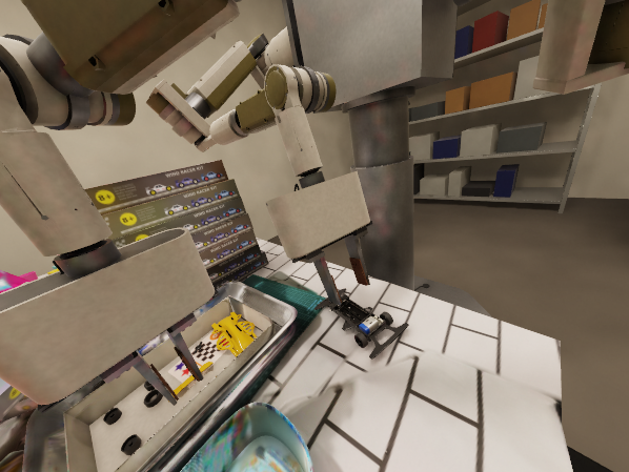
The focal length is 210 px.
Q1. camera to the dark car kit box @ (200, 202) distance pls
A rough figure will do.
A1. ~0.44 m

Q2. The black chassis @ (368, 322) closer than 0.6 m to the lens? Yes or no?
A2. yes

Q3. Please tell me the depth of the yellow body shell @ (243, 336) as seen from the camera. A rough figure will do.
A3. ~0.36 m

Q4. Which has the larger depth value, pixel (102, 261) or pixel (44, 5)?
A4. pixel (102, 261)

